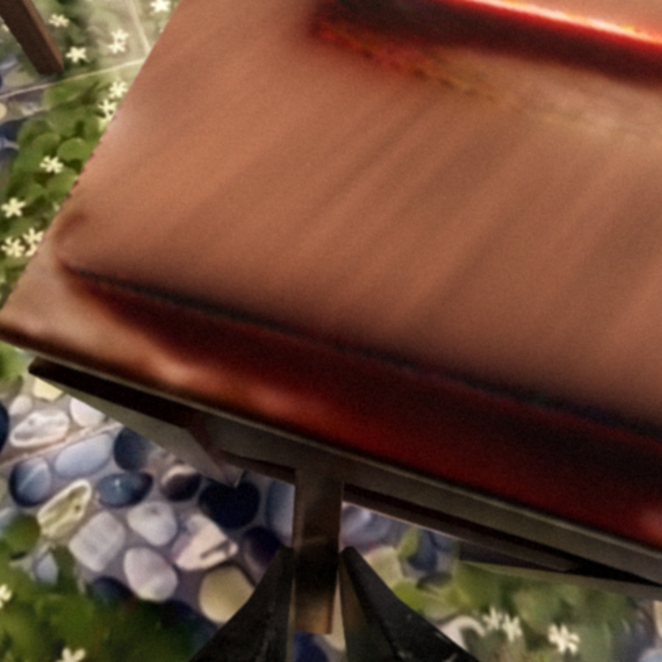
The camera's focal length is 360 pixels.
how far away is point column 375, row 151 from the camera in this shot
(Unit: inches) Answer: 3.3 in.
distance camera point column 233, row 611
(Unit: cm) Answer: 23.5 cm.
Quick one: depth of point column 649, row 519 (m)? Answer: 0.057 m.
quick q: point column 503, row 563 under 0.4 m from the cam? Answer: Yes.
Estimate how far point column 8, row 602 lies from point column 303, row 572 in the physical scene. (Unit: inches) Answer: 11.5 in.
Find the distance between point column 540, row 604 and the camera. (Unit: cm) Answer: 26.8 cm.
